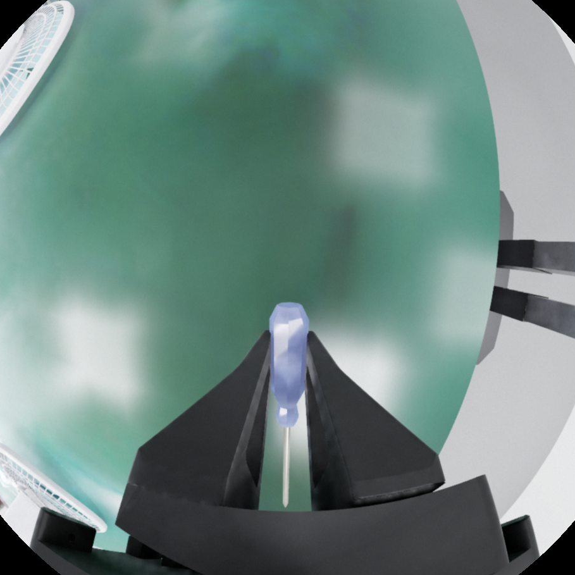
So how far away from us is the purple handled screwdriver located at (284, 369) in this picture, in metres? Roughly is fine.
0.10
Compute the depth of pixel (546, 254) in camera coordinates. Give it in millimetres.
262
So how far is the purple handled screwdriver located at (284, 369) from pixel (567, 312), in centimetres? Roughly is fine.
43
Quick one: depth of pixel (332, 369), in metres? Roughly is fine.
0.07
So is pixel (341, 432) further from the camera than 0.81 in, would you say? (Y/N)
Y
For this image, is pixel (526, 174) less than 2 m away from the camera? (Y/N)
Y
